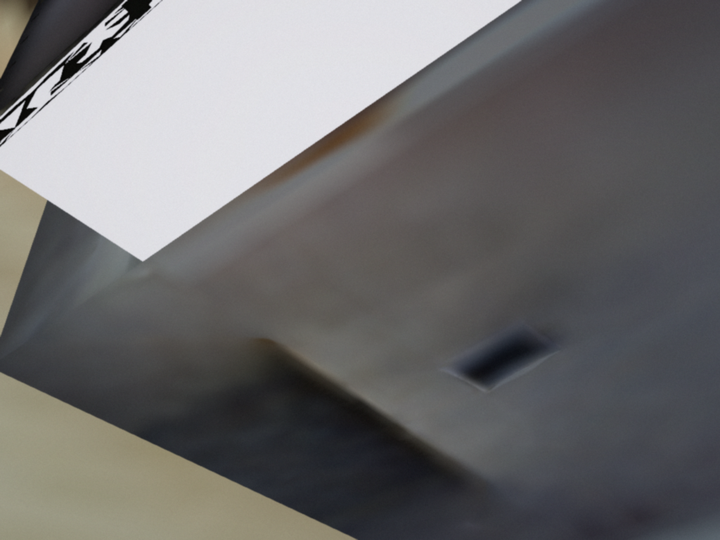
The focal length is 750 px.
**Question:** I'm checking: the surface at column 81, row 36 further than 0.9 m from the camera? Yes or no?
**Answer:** Yes.

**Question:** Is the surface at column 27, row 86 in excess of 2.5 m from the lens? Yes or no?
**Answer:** No.

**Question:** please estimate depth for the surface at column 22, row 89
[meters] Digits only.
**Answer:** 1.68

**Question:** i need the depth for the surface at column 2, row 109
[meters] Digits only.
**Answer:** 1.70

